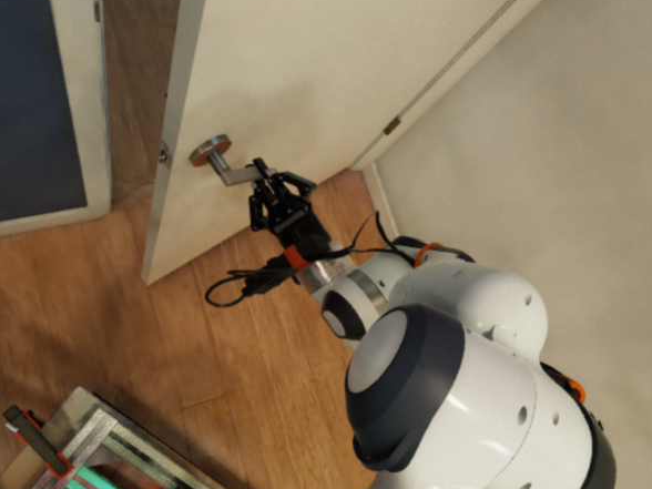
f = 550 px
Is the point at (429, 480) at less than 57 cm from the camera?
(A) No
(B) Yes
(B)
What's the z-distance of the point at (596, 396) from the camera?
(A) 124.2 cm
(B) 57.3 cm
(A)
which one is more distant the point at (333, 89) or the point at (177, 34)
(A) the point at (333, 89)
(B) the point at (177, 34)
(A)
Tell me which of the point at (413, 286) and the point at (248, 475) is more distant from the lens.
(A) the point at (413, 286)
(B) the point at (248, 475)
(B)
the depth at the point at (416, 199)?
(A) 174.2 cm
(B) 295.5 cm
(A)
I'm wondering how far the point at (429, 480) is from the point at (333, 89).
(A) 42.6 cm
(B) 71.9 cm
(B)
